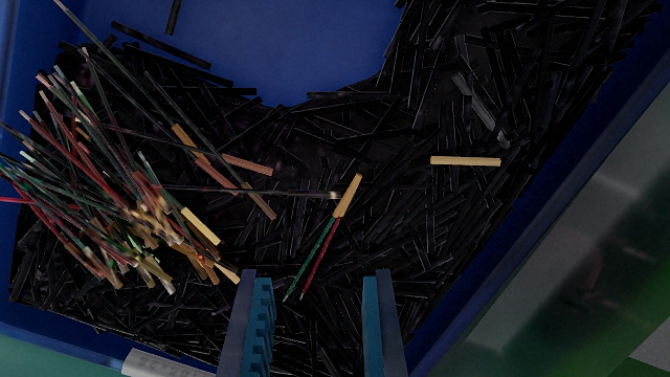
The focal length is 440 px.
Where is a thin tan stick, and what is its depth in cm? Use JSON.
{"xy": [470, 162], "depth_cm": 12.6}
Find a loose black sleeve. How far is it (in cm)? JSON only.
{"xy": [173, 21], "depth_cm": 13.1}
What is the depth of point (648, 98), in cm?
12.0
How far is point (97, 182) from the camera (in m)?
0.120
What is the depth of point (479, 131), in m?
0.127
